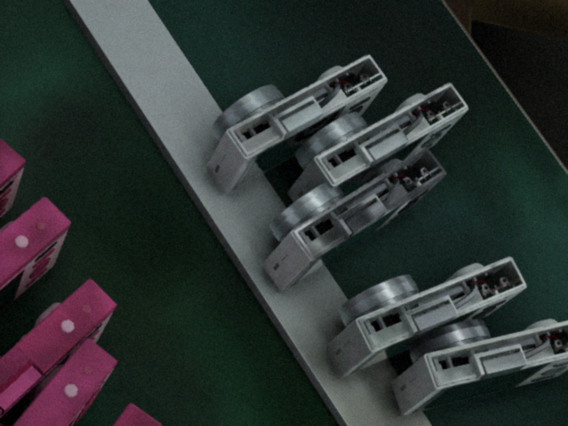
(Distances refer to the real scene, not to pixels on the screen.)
straight-line distance point (198,73) to point (14,143) = 0.132 m
point (42,126) depth from viewpoint = 0.822 m
lens-to-point (14,143) distance = 0.812 m
viewer distance to point (331,205) = 0.779 m
point (291,79) → point (331,205) length = 0.133 m
